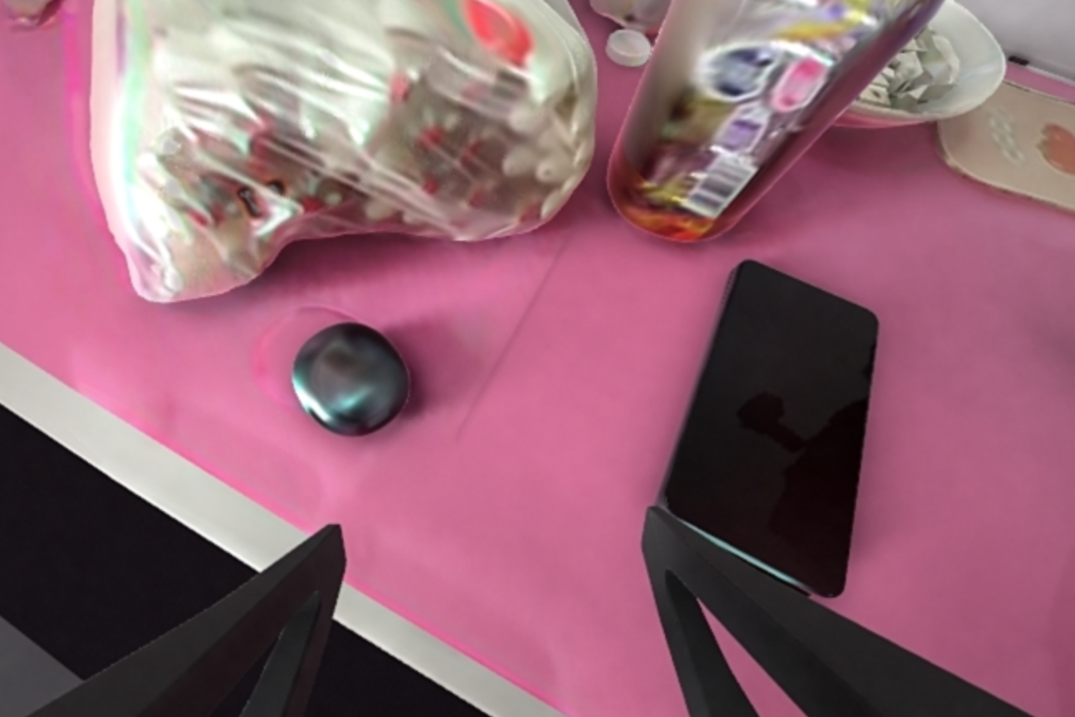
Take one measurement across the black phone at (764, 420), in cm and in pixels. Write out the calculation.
Real span ≈ 8.3 cm
Edge pixels: (690, 395), (862, 454)
Apparent span = √((862 - 690)² + (454 - 395)²) = 182 px
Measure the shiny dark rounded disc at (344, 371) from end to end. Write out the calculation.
Real span ≈ 5.7 cm
Edge pixels: (316, 333), (386, 426)
Apparent span = √((386 - 316)² + (426 - 333)²) = 116 px
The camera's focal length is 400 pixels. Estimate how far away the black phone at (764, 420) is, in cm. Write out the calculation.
Depth = focal length · real span / apparent span = 400 · 8.3 / 182 = 18.2 cm
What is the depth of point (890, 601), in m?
0.179
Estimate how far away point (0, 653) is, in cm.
71.5
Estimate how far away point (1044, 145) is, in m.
0.317
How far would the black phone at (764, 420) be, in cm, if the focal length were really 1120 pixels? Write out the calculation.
Depth = focal length · real span / apparent span = 1120 · 8.3 / 182 = 51.1 cm
